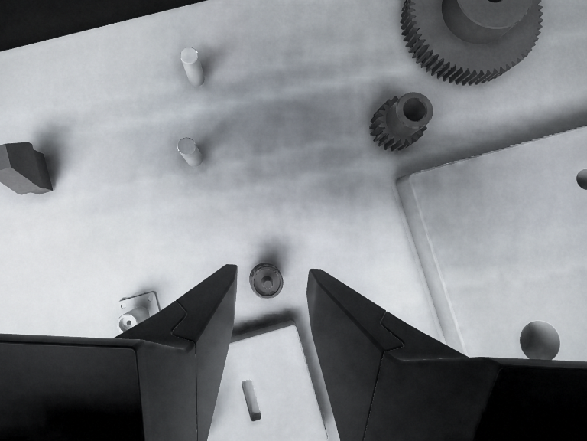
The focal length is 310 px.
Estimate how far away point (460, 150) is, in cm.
14.9
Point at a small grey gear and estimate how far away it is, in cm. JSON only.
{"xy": [400, 118], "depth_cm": 12.8}
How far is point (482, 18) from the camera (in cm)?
13.3
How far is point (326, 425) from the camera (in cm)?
13.8
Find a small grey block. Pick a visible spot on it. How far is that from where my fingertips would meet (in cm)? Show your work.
Where the fingertips would meet: pixel (272, 281), depth ~ 10.9 cm
Small grey block: pixel (11, 171), depth ~ 12.1 cm
Ahead = object depth - fingertip depth = 12.1 - 10.9 = 1.2 cm
Right of the fingertips ~ -10.2 cm
Down from the fingertips ~ -4.0 cm
Total distance = sqrt(ahead**2 + right**2 + down**2) = sqrt(1.2**2 + (-10.2)**2 + (-4.0)**2) = 11.0 cm
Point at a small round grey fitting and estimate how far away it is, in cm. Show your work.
Location: (267, 277)
Opposite edges: (251, 288), (280, 273)
Size in pixels = sqrt((280 - 251)**2 + (288 - 273)**2) = 33 px
Physical size ~ 1.3 cm
Depth = focal length * physical size / size in pixels = 310 * 1.3 / 33 = 12.2 cm
